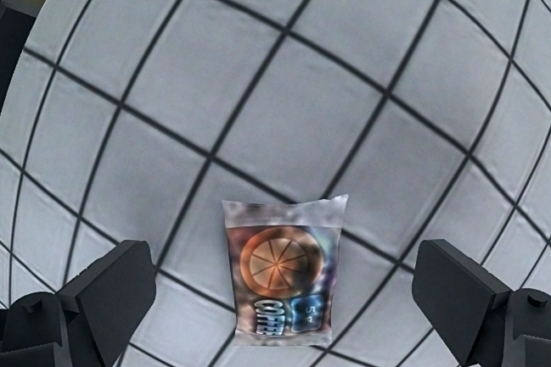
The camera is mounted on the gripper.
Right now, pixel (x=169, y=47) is 8 centimetres from the gripper tips.
